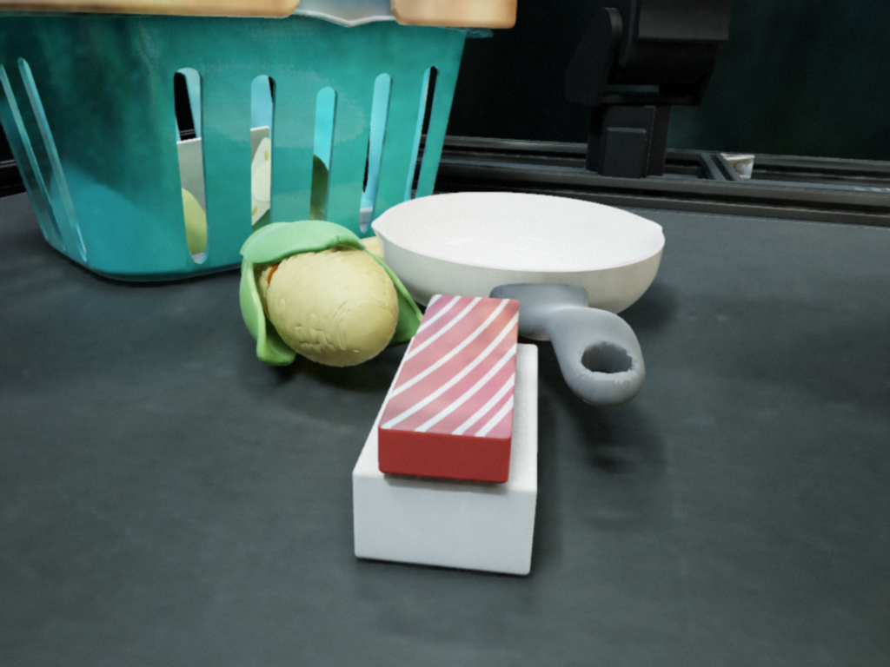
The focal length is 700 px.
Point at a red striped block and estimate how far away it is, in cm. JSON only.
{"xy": [430, 432], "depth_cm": 13.0}
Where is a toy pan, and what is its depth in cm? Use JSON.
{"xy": [509, 239], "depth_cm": 34.6}
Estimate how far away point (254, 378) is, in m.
0.225
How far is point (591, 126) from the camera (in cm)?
51.2
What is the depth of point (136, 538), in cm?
15.2
